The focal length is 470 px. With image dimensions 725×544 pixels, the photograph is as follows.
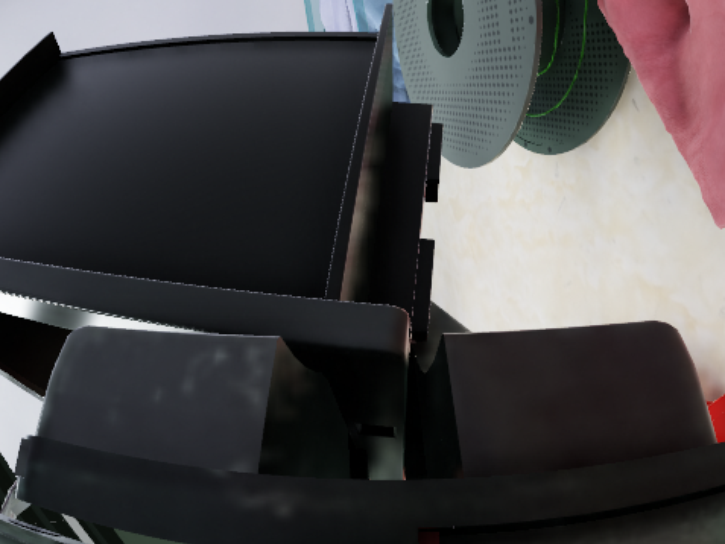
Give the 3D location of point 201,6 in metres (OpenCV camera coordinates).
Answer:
(-0.282, -0.435, 0.674)

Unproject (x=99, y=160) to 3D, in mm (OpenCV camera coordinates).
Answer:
(-50, -20, 78)

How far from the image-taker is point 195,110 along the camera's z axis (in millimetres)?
84

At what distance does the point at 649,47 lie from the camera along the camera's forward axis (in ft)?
0.531

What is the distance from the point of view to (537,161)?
32.1cm

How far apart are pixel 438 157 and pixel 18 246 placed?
3.41 inches

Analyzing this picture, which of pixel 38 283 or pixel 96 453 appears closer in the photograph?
pixel 96 453

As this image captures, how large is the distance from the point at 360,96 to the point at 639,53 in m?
0.156

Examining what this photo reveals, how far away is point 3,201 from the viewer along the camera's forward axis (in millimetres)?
74

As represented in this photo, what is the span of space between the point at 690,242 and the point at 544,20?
0.154 m

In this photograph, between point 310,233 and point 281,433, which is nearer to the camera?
point 281,433

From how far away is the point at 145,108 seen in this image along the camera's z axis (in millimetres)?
87

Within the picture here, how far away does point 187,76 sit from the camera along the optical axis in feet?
0.305

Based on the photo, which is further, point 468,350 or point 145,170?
point 145,170

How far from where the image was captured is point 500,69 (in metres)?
0.217

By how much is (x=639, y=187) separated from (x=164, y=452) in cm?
26.5

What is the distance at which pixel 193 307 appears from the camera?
0.050 meters

